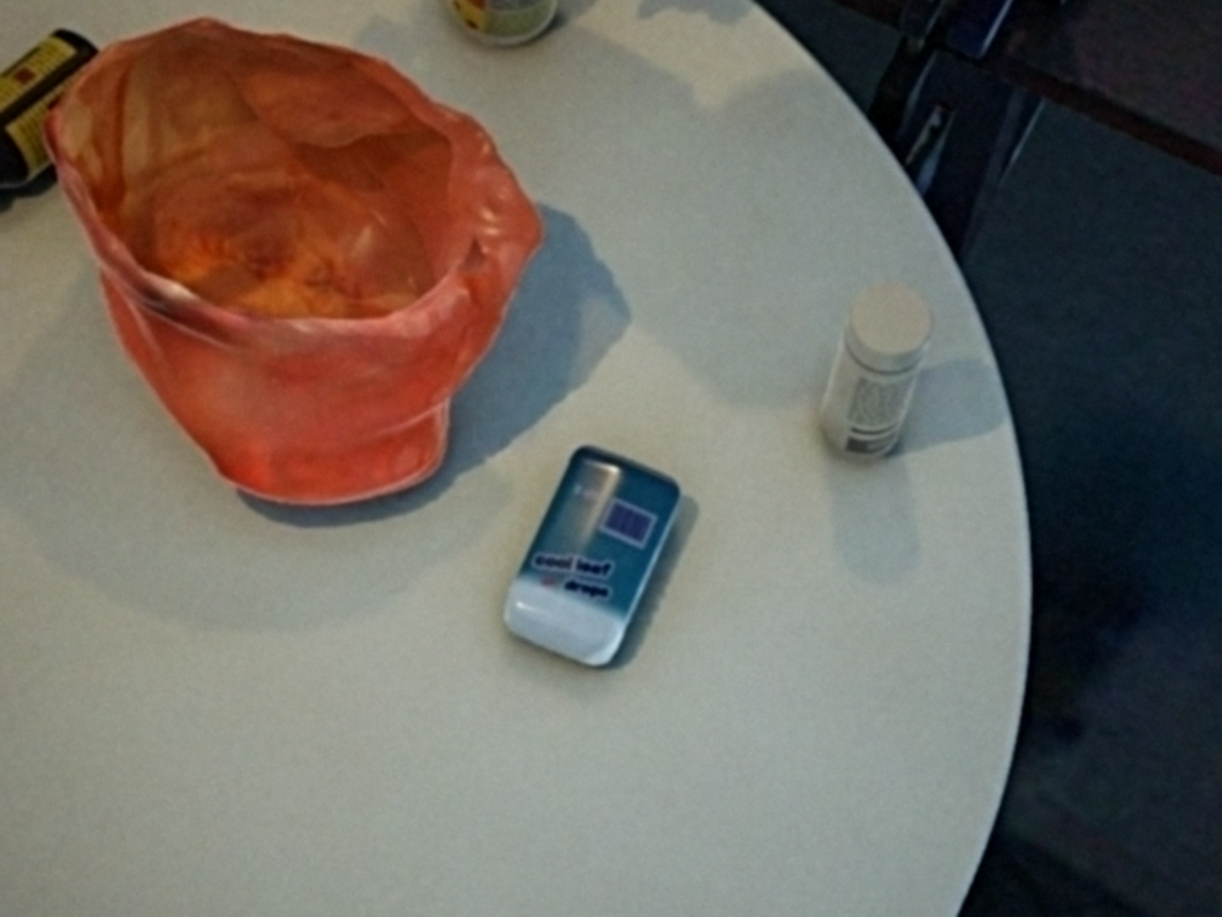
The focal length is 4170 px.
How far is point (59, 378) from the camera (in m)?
2.111
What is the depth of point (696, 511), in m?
2.114
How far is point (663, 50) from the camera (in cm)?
224.0
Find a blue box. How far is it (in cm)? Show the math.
Location: (627, 511)
Edge pixels: (549, 649), (633, 461)
Size in the image = √((633 − 549)² + (649 − 461)²) = 206 px
True size ≈ 10.5 cm
Distance from the camera = focal length × true size ÷ size in the image = 4170 × 10.5 ÷ 206 = 212.5 cm
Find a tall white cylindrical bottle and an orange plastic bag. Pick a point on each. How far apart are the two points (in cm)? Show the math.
Tall white cylindrical bottle: pixel (860, 394), depth ≈ 207.6 cm
Orange plastic bag: pixel (315, 260), depth ≈ 215.3 cm
Gap in the image plane ≈ 28.7 cm
Depth gap = 215.3 − 207.6 = 7.7 cm
Total distance = √(gap in the image plane² + depth gap²) = √(28.7² + 7.7²) = 29.7 cm
